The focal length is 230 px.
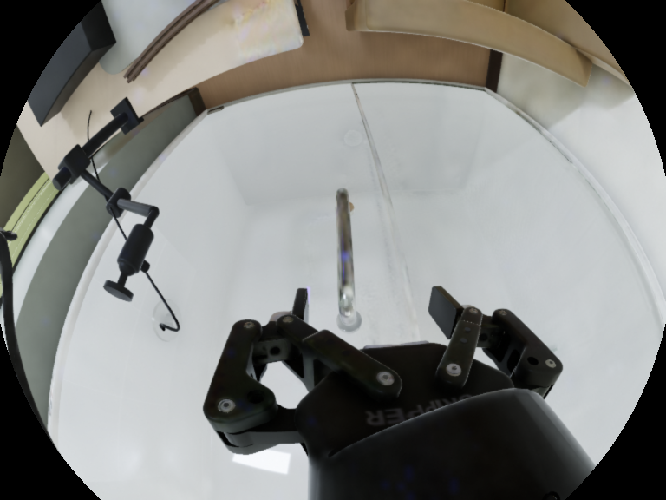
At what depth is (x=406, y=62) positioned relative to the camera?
2.793 feet

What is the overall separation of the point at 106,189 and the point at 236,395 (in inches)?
19.10

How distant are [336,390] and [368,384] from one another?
0.01 meters

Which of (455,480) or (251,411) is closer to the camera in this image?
(455,480)

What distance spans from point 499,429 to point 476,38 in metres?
0.62

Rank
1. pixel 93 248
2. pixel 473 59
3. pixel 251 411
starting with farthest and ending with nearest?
pixel 473 59 → pixel 93 248 → pixel 251 411

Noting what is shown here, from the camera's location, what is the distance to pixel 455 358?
0.07 meters

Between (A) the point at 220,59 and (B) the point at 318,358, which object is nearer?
(B) the point at 318,358

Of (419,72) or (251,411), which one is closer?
(251,411)

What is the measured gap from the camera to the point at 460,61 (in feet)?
2.62

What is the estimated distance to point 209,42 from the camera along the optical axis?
27.8 centimetres

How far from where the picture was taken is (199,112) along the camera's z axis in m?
0.97

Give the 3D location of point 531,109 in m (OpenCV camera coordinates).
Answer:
(0.851, -0.602, 0.622)

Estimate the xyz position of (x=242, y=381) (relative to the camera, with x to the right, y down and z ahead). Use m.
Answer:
(-0.031, 0.045, 0.067)

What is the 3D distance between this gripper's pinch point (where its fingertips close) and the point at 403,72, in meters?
1.21

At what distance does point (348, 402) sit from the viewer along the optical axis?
64 mm

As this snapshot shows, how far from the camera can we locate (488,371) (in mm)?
70

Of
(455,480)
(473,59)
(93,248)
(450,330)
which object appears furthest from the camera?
(473,59)

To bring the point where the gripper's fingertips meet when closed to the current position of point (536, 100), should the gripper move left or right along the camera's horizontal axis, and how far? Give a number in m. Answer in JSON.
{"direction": "right", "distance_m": 0.819}

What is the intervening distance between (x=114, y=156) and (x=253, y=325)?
2.854 ft

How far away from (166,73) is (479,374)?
63.1 centimetres

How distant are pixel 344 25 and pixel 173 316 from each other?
1227mm

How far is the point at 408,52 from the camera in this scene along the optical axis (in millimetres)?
808

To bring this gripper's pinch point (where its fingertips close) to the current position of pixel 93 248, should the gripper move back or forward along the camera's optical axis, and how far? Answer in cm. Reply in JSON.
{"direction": "forward", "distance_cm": 26.7}

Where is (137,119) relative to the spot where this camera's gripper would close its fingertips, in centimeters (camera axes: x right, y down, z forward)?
(-50.0, -34.7, 19.6)

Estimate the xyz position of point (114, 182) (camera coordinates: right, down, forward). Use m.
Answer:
(-0.721, -0.221, 0.511)

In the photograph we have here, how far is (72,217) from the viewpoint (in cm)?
35.5
